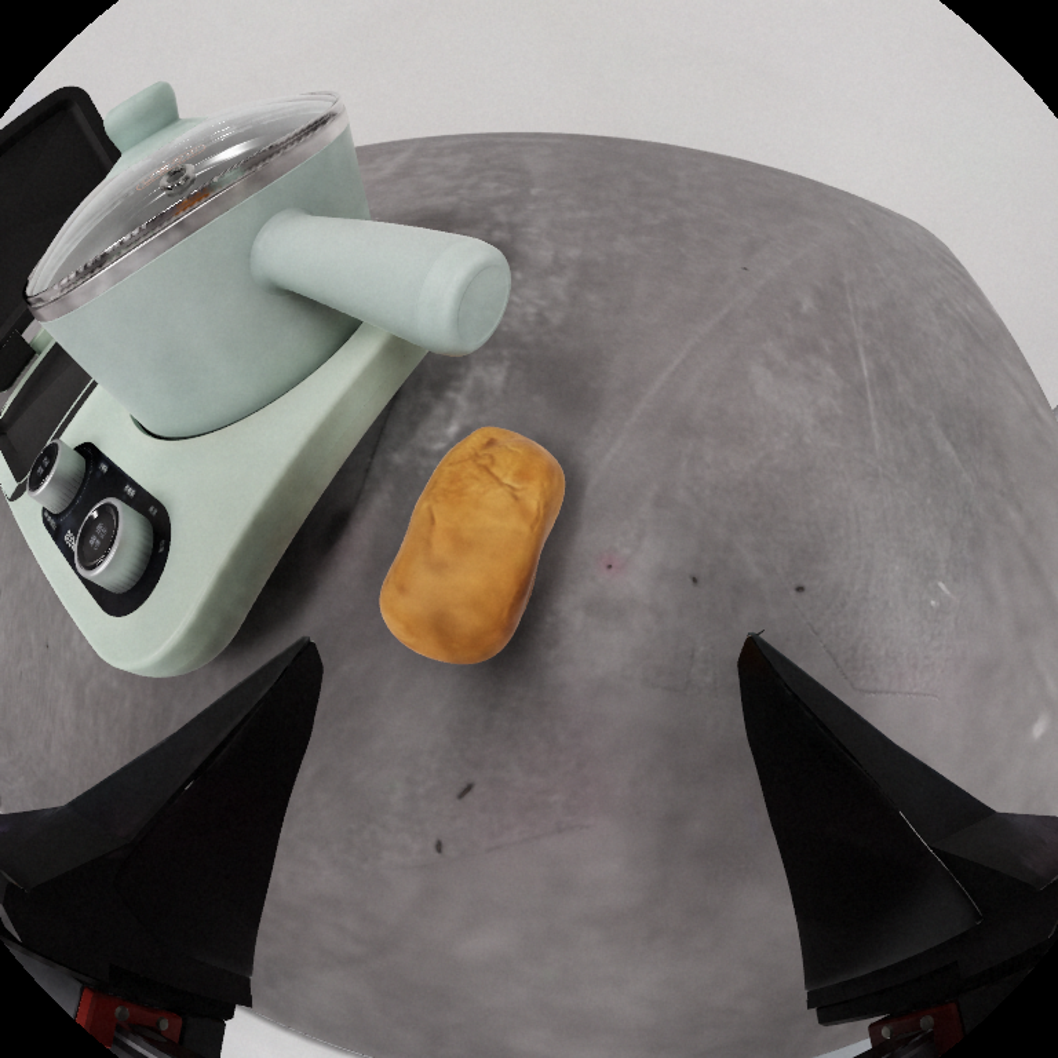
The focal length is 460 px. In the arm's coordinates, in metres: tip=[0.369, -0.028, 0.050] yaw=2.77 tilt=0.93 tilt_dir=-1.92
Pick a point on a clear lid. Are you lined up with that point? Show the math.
Clear lid: at (223, 148)
Going straight down, the gripper lands at: (535, 692)
Offset right in the picture: about -0.095 m
Offset up in the picture: about 0.134 m
Picture right, in the arm's axes = (cos(yaw), sin(yaw)) = (cos(2.77), sin(2.77)) = (-0.932, 0.363)
Picture up, in the arm's axes = (-sin(yaw), cos(yaw)) = (-0.363, -0.932)
Move = offset right * picture right + offset up * picture up = -0.095 * (-0.932, 0.363) + 0.134 * (-0.363, -0.932) = (0.040, -0.159) m
Target = tip + move = (0.369, -0.028) + (0.040, -0.159) = (0.409, -0.187) m
Distance to move = sqrt(0.040^2 + (-0.159)^2) = 0.164 m
Lined up (within 0.02 m)? 0.164 >= 0.02, so no
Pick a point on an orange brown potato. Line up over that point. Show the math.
Orange brown potato: at (445, 604)
Going straight down, the gripper lands at: (535, 692)
Offset right in the picture: about -0.026 m
Offset up in the picture: about 0.022 m
Picture right, in the arm's axes = (cos(yaw), sin(yaw)) = (cos(2.77), sin(2.77)) = (-0.932, 0.363)
Picture up, in the arm's axes = (-sin(yaw), cos(yaw)) = (-0.363, -0.932)
Move = offset right * picture right + offset up * picture up = -0.026 * (-0.932, 0.363) + 0.022 * (-0.363, -0.932) = (0.016, -0.030) m
Target = tip + move = (0.369, -0.028) + (0.016, -0.030) = (0.385, -0.058) m
Distance to move = sqrt(0.016^2 + (-0.030)^2) = 0.034 m
Lined up already (within 0.02 m)? 0.034 >= 0.02, so no
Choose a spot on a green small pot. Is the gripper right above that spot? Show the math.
Green small pot: at (294, 287)
Going straight down, the gripper lands at: (535, 692)
Offset right in the picture: about -0.072 m
Offset up in the picture: about 0.103 m
Picture right, in the arm's axes = (cos(yaw), sin(yaw)) = (cos(2.77), sin(2.77)) = (-0.932, 0.363)
Picture up, in the arm's axes = (-sin(yaw), cos(yaw)) = (-0.363, -0.932)
Move = offset right * picture right + offset up * picture up = -0.072 * (-0.932, 0.363) + 0.103 * (-0.363, -0.932) = (0.030, -0.122) m
Target = tip + move = (0.369, -0.028) + (0.030, -0.122) = (0.399, -0.150) m
Distance to move = sqrt(0.030^2 + (-0.122)^2) = 0.126 m
Lined up (within 0.02 m)? 0.126 >= 0.02, so no
